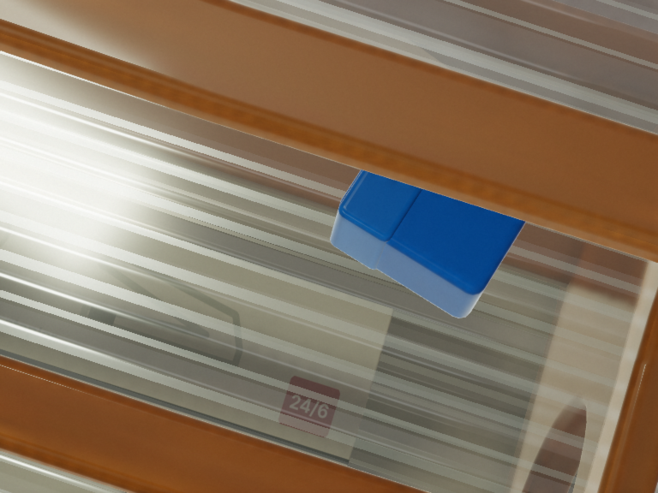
1. Is the surface at x=489, y=127 out past 0.18 meters from the camera? Answer yes or no.
Yes
2. camera to the surface at x=111, y=398 distance pls
Around 0.429 meters
3. What's the z-distance of the surface at x=397, y=191 from the camera?
Around 0.426 meters
